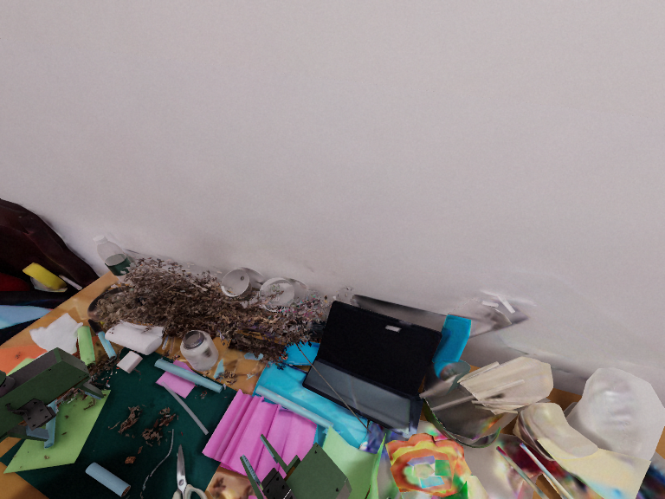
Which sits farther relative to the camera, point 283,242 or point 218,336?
point 218,336

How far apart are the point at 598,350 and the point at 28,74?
1.497m

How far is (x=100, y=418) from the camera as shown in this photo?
56.3cm

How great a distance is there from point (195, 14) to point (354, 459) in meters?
0.895

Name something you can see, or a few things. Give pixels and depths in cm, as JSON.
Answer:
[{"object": "light green paper sheet", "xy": [66, 447], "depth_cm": 51.9}, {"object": "black tablet case", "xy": [384, 368], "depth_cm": 61.4}, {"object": "dark green cutting mat", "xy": [146, 393], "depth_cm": 60.9}, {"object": "bright blue sheet", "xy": [306, 399], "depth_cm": 60.1}, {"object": "light blue paper tube", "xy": [116, 482], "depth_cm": 47.4}]

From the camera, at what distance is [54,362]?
0.415 m

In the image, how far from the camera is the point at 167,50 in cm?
38.5

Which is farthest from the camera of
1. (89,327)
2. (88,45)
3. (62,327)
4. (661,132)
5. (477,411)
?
(89,327)

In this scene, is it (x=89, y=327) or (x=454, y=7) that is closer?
(x=454, y=7)

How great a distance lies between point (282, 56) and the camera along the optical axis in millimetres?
353

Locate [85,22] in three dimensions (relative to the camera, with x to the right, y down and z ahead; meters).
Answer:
(-0.428, -0.393, 0.387)

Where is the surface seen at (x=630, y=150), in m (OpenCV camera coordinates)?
(0.433, -0.144, 0.325)

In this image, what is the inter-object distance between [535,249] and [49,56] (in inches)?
40.94

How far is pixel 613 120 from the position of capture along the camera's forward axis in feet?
1.017

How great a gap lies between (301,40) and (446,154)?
0.946 ft

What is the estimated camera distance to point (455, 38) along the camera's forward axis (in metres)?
0.296

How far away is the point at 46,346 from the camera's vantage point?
639 mm

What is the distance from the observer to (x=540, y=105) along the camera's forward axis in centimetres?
31.7
